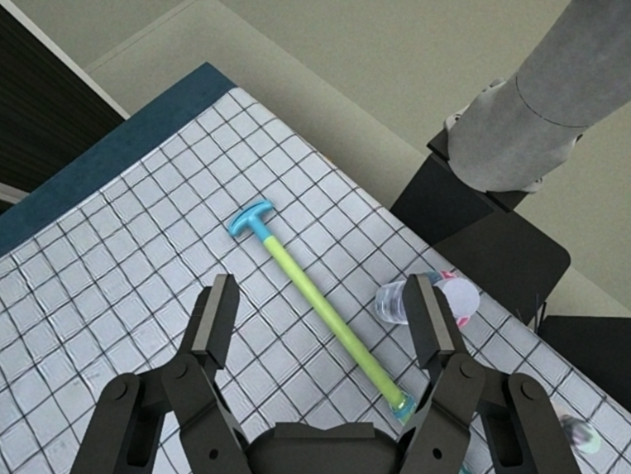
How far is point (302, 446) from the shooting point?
78 millimetres

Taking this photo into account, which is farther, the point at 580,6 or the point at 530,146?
the point at 530,146

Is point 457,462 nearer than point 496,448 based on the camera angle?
Yes

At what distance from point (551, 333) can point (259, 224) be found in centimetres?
77.2

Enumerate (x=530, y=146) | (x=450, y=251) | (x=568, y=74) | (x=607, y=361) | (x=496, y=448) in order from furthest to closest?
(x=450, y=251), (x=607, y=361), (x=530, y=146), (x=568, y=74), (x=496, y=448)

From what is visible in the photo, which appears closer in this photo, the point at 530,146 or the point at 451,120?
the point at 530,146

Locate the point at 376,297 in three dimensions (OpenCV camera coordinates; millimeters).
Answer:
(85, 84, 361)

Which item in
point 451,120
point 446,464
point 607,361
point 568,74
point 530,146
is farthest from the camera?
point 607,361

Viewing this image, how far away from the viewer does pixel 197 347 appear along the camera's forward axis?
9.8cm

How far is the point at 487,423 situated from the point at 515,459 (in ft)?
0.04

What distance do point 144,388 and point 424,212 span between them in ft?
1.90

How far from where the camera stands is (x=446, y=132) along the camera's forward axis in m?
0.45

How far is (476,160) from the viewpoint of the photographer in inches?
15.34

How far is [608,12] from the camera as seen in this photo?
8.15 inches

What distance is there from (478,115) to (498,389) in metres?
0.40

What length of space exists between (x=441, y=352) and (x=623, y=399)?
2.358 feet

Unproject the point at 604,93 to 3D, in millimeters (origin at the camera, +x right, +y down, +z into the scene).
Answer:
(276, -136, 247)

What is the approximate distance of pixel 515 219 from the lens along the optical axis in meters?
1.00

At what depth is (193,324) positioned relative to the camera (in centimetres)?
10.8

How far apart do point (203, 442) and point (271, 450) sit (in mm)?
20

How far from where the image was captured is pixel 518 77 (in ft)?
1.00

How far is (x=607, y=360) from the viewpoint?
1.619ft

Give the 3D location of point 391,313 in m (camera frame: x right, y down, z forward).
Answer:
(0.087, 0.088, 0.298)
